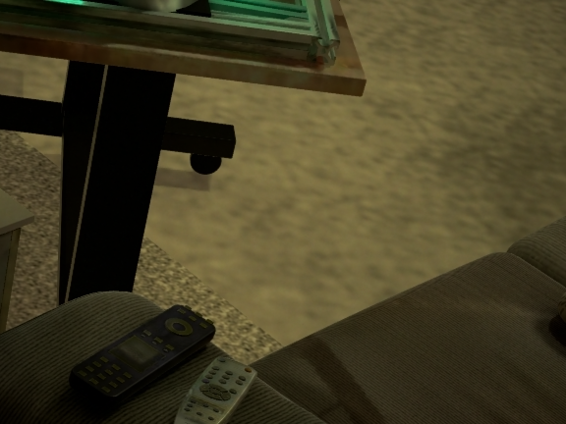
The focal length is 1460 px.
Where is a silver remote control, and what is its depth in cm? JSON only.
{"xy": [215, 400], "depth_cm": 135.3}
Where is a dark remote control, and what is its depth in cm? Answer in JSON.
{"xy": [187, 332], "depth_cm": 147.1}
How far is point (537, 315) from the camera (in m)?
2.167
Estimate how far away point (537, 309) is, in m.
2.181
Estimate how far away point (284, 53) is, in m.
1.924
